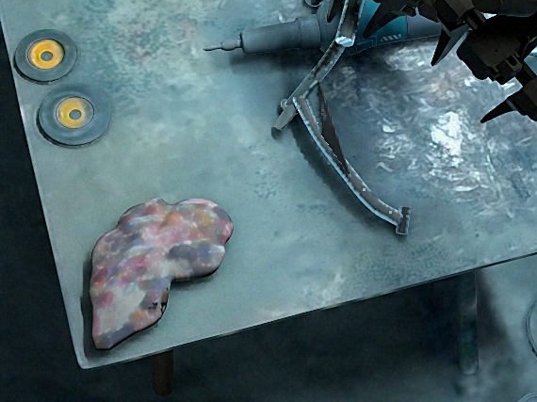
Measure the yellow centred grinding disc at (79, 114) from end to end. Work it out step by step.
Physical size ~ 9.6 cm
Edges: (37, 114), (110, 114)
Size in pixels = 110 - 37 = 73 px
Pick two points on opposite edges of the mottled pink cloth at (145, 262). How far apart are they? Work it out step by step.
Physical size ~ 20.6 cm
Edges: (92, 309), (214, 203)
Size in pixels = sqrt((214 - 92)**2 + (309 - 203)**2) = 162 px
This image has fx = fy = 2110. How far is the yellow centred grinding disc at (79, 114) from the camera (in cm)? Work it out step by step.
Depth = focal length * physical size / size in pixels = 2110 * 9.6 / 73 = 277.5 cm
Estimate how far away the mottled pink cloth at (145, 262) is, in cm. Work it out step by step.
Depth = focal length * physical size / size in pixels = 2110 * 20.6 / 162 = 268.3 cm
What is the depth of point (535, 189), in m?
2.721
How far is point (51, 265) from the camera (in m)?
3.046
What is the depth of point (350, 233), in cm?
268.5
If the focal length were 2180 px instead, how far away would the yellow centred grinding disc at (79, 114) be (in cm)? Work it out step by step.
Depth = focal length * physical size / size in pixels = 2180 * 9.6 / 73 = 286.7 cm
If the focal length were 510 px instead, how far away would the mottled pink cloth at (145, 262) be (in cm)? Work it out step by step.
Depth = focal length * physical size / size in pixels = 510 * 20.6 / 162 = 64.9 cm
